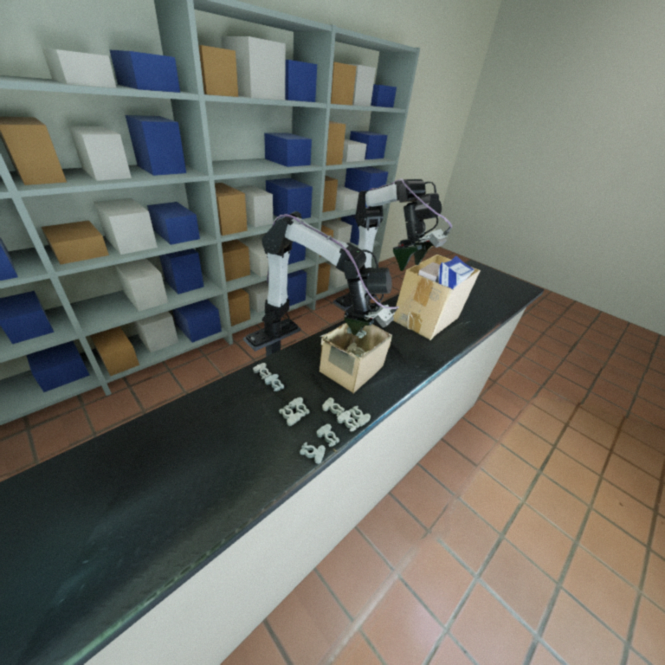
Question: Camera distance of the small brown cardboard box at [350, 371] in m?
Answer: 1.01 metres

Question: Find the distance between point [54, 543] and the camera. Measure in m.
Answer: 0.66 metres

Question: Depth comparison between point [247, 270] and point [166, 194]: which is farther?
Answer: point [247, 270]

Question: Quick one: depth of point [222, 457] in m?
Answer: 0.83 metres

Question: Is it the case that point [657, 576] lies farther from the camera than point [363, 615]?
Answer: yes

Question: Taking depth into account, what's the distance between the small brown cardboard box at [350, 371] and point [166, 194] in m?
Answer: 1.94 metres

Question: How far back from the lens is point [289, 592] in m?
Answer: 1.41 metres

